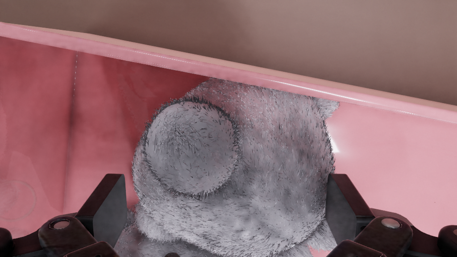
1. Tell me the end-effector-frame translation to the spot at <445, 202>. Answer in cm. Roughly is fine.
Right: 13 cm, then down: 3 cm, then forward: 5 cm.
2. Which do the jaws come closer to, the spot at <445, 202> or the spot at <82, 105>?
The spot at <82, 105>.
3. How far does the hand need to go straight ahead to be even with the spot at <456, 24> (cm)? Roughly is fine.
~5 cm.
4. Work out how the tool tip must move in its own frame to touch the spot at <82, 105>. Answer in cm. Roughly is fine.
Left: 8 cm, then up: 3 cm, then forward: 5 cm.
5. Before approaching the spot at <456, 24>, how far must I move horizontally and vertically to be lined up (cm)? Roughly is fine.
Right: 12 cm, then up: 7 cm.
